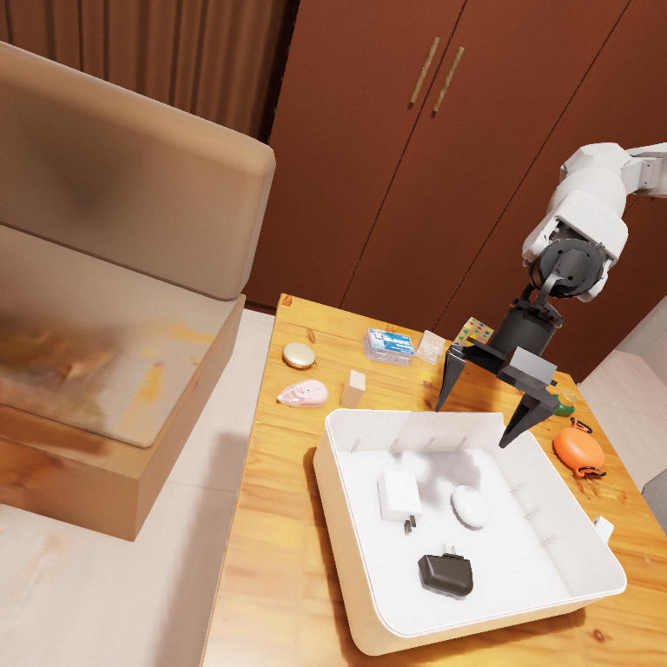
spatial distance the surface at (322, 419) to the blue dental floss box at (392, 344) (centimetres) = 22.4
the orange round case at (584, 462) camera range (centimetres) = 70.7
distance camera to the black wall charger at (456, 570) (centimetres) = 49.2
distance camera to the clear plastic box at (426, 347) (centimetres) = 82.0
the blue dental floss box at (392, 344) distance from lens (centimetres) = 78.6
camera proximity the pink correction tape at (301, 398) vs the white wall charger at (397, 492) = white wall charger
